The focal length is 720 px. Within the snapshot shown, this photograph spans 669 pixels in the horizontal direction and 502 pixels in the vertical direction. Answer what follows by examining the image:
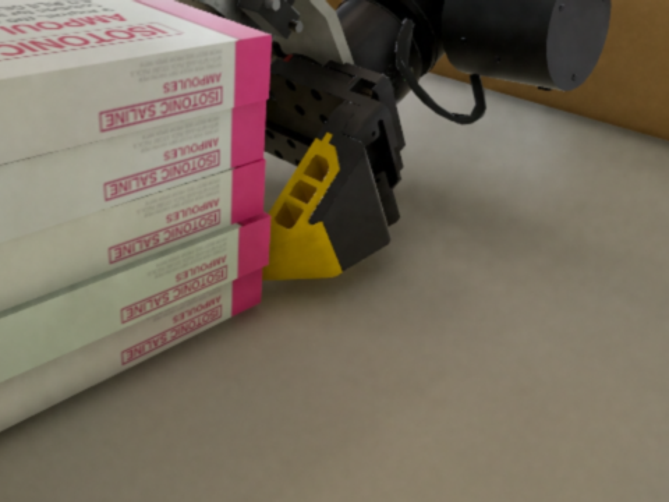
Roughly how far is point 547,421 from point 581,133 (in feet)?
1.084

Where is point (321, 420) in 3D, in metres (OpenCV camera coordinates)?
(-0.005, 0.059, 0.253)

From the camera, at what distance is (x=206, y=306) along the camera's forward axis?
0.283 m

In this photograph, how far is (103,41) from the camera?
0.223 meters

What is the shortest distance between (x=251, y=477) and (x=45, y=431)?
70 millimetres

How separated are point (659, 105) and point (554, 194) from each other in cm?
15.7

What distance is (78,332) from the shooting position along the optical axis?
0.236 metres

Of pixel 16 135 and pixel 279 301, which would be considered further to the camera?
pixel 279 301

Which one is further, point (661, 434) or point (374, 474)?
point (661, 434)

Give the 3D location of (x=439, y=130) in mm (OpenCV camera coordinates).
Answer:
(75, -86, 514)

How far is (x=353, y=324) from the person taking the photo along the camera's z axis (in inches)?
11.97

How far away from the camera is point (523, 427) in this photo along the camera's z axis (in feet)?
0.853

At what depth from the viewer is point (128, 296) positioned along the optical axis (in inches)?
9.67

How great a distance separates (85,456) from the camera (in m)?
0.230

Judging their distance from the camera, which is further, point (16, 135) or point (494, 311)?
point (494, 311)

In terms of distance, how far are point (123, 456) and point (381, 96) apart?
0.590 feet

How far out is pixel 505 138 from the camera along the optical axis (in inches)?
20.17

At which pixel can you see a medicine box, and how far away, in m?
(180, 279), 0.260 m
